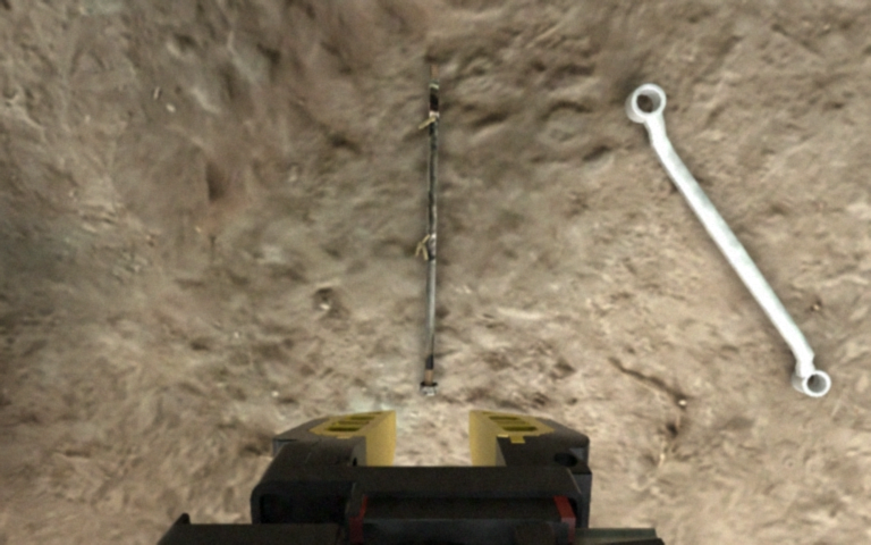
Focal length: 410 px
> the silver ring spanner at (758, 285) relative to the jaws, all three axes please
Move the gripper 18.0cm right, 4.8cm up and 6.1cm forward.
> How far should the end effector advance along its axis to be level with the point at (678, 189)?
Looks like 7.3cm.
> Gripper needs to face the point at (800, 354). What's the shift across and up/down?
Shift it 20.5cm right and 1.0cm up.
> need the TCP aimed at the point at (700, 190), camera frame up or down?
Nudge it up.
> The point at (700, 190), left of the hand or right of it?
That's right.
